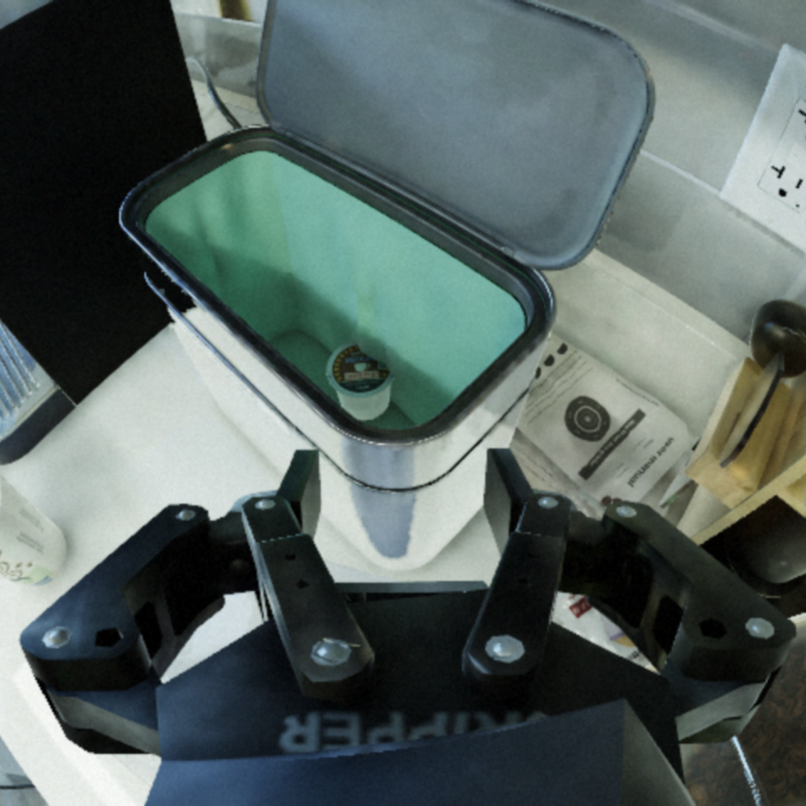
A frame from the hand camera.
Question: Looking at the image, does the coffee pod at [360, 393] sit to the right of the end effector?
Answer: nope

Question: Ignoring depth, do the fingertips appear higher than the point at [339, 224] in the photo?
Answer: nope

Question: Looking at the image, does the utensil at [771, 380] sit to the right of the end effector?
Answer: yep

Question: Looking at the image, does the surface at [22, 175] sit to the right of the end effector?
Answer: nope

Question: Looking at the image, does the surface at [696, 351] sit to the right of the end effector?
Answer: yep

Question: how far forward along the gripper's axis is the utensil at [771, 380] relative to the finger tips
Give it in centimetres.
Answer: 7.5cm

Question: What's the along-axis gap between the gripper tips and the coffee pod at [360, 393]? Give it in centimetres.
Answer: 19.6cm

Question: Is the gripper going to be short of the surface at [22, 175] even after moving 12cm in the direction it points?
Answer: yep

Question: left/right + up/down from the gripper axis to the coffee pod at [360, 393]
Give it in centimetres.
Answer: left by 2.6cm; down by 3.0cm

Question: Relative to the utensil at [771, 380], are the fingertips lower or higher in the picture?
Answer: lower

